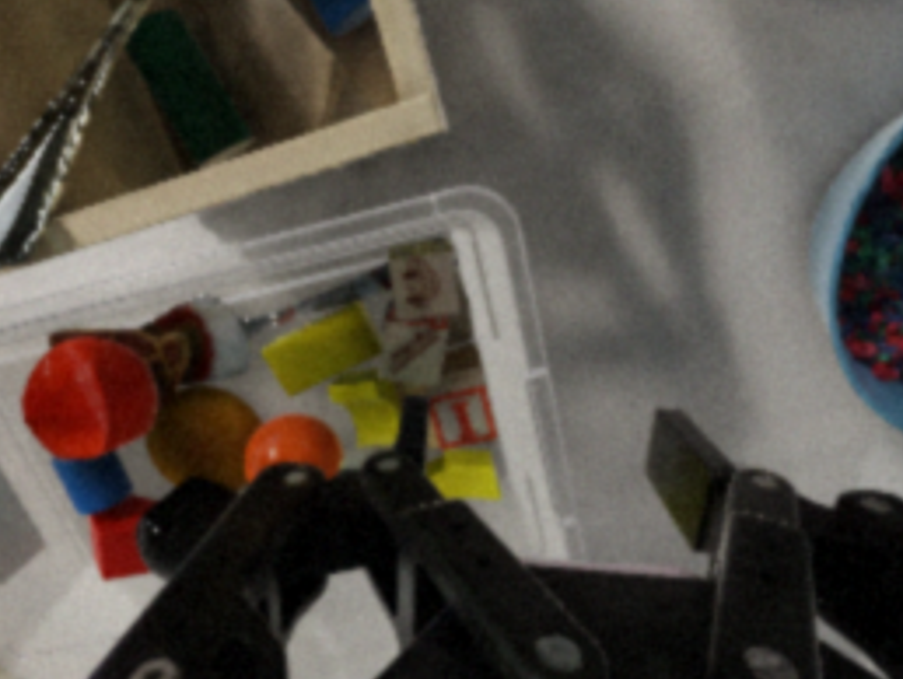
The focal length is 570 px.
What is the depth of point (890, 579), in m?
0.115
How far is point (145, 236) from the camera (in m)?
0.301
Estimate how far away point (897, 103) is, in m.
0.268
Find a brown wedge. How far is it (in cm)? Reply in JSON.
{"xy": [257, 19], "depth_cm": 22.3}
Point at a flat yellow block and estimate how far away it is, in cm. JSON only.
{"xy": [337, 330], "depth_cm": 29.6}
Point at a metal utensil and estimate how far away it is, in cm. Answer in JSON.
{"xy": [1, 222], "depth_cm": 15.4}
